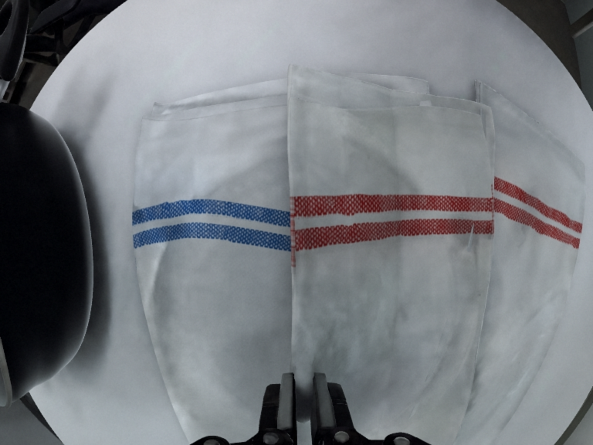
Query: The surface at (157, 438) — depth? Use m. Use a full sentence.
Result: From the lens, the surface at (157, 438) is about 0.167 m away.
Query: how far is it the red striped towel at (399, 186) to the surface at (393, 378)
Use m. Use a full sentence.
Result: A straight line from the red striped towel at (399, 186) to the surface at (393, 378) would be 0.128 m long.
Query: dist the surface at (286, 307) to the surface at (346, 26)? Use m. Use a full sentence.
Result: Measured in 3D, the distance from the surface at (286, 307) to the surface at (346, 26) is 0.195 m.
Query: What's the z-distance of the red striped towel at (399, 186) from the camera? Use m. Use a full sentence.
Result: The z-distance from the camera to the red striped towel at (399, 186) is 0.142 m.
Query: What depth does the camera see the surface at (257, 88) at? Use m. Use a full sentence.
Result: The surface at (257, 88) lies at roughly 0.145 m from the camera.
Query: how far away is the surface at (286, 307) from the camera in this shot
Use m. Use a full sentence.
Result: The surface at (286, 307) lies at roughly 0.151 m from the camera.
